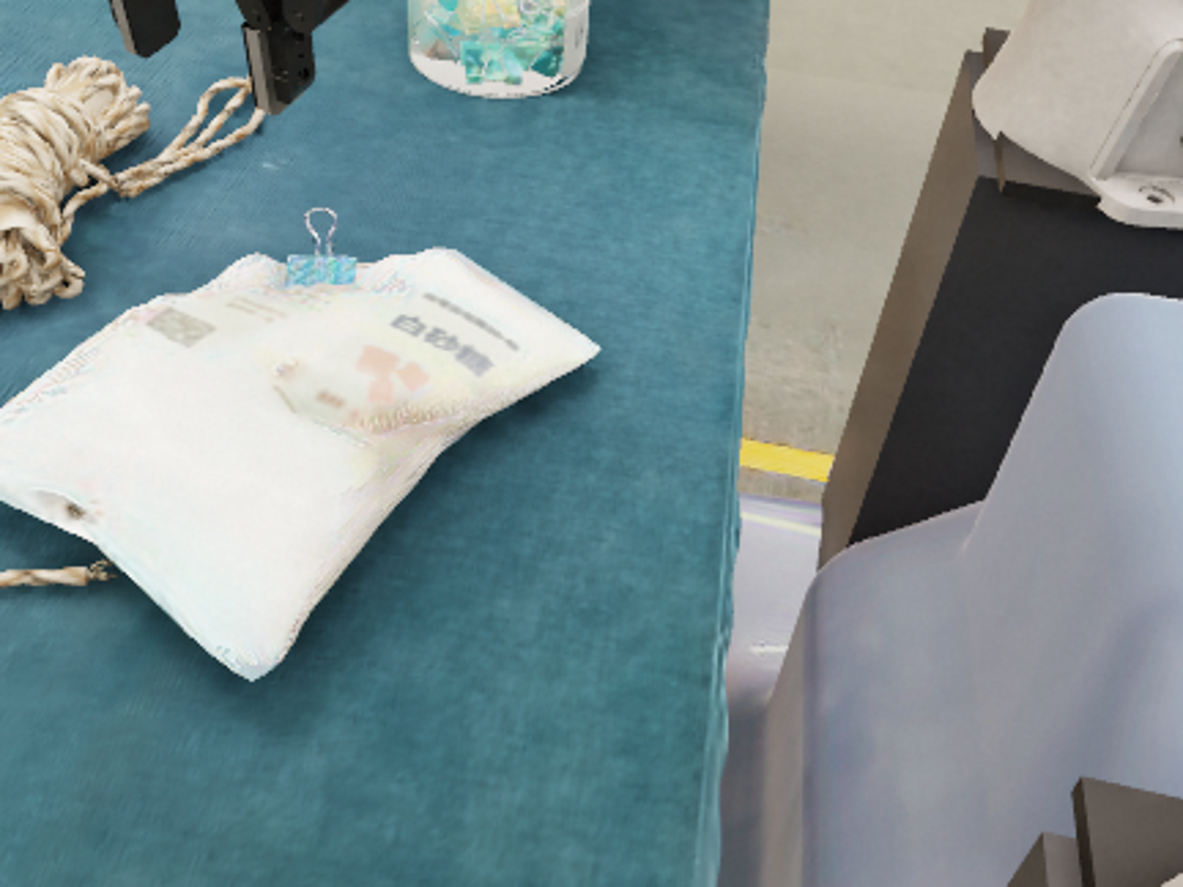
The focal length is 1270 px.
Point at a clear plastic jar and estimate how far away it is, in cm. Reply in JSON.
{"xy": [516, 36], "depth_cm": 63.5}
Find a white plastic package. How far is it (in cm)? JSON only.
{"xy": [234, 477], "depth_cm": 39.6}
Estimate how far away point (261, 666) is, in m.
0.368
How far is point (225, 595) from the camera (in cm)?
37.9
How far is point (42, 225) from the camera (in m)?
0.512
